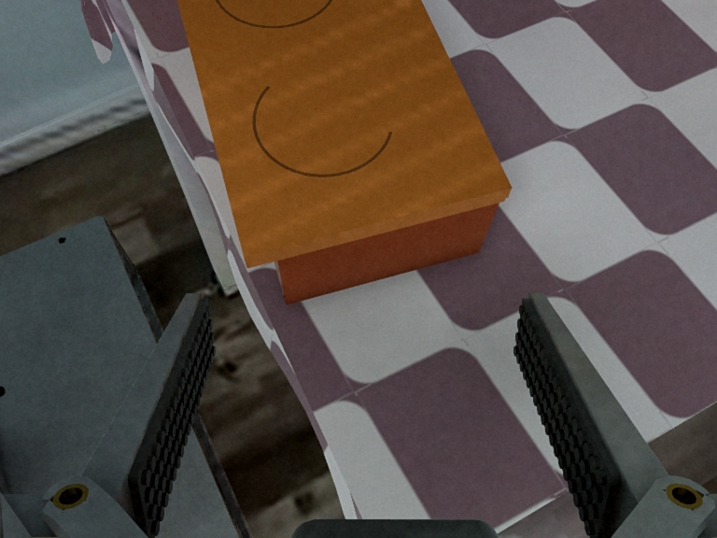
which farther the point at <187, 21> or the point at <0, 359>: point at <0, 359>
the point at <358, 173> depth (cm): 32.4
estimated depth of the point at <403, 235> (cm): 33.5
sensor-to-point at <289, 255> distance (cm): 31.4
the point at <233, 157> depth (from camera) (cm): 32.6
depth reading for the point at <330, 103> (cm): 34.2
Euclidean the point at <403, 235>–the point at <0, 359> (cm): 66.6
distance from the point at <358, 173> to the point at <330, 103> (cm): 4.6
